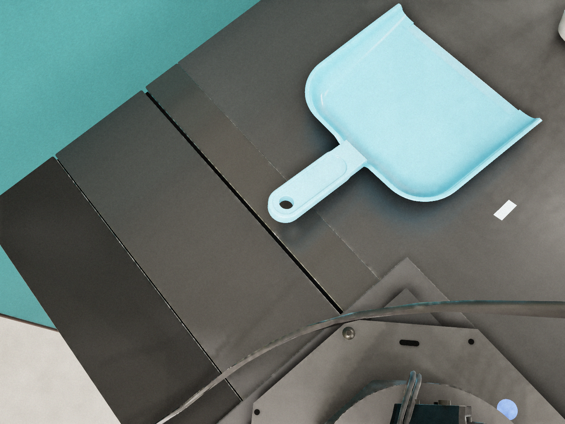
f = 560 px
i need the depth for the blue dustpan seen at (386,77) Answer: Approximately 45.0 cm.
Give me the depth of the surface at (517,334). Answer: Approximately 38.8 cm.
How far does the camera sit from the surface at (539,192)? Answer: Approximately 42.0 cm.
Could you figure out which of the surface at (149,62) and the surface at (383,385) is farther away? Answer: The surface at (149,62).
Where along the depth axis is the surface at (521,219), counting from the camera? Answer: Approximately 41.4 cm.
